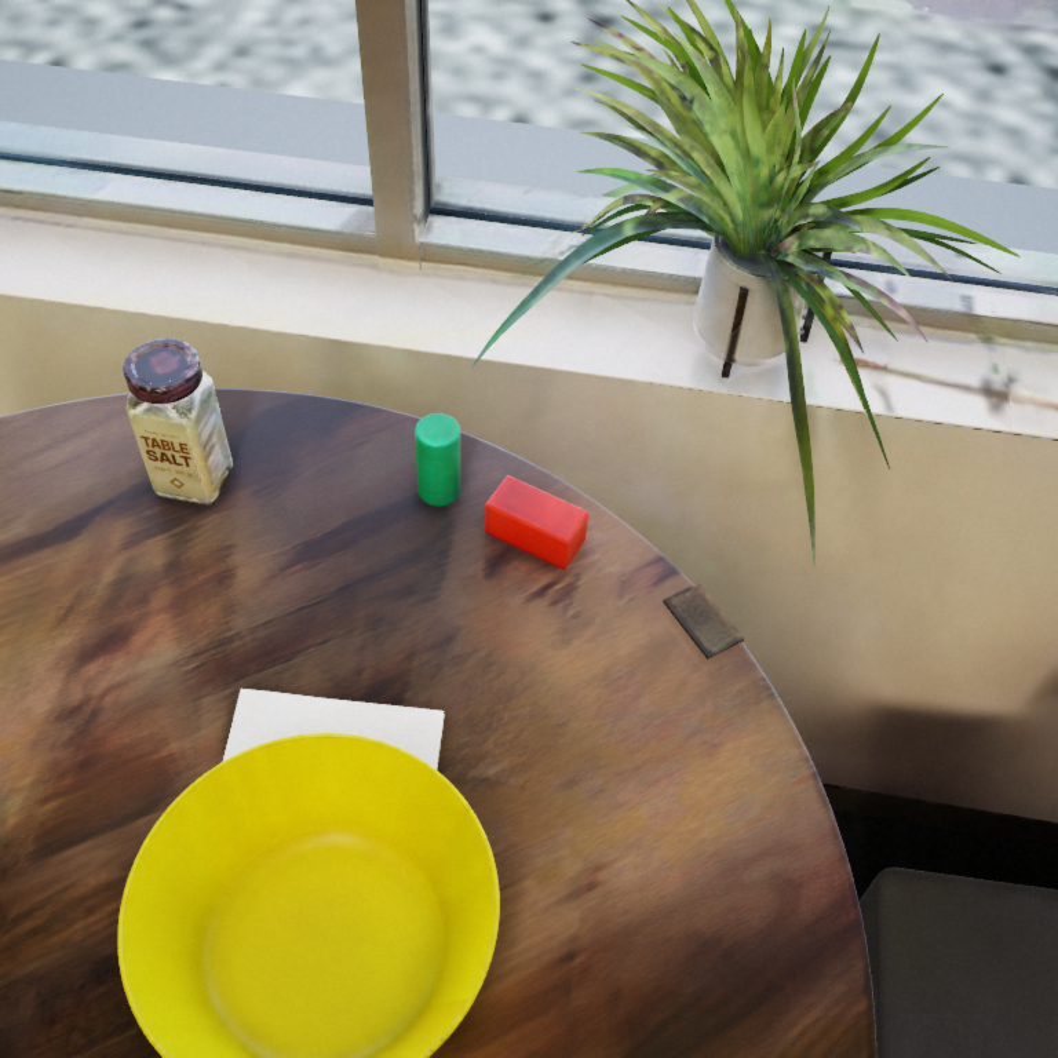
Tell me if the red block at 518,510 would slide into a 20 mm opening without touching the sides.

No

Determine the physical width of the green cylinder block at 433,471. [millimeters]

Approx. 28 mm

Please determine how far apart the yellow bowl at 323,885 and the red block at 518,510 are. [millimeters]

Approx. 254 mm

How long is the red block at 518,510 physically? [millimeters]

Approx. 66 mm

